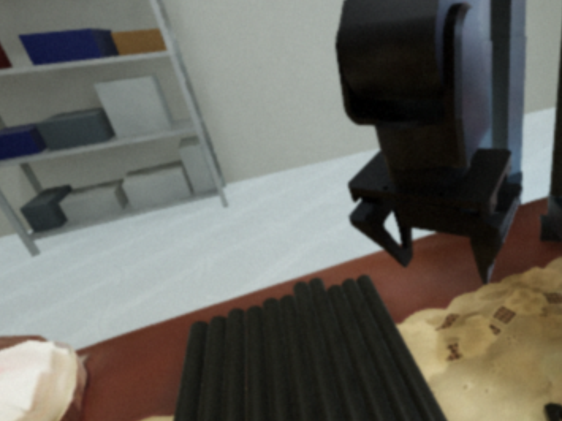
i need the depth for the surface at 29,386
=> 36.8 cm.
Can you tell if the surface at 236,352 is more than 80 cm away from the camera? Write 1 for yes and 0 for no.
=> 0
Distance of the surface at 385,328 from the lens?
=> 32.0 cm.
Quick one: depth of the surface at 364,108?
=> 22.9 cm.
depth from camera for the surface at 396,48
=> 17.9 cm.
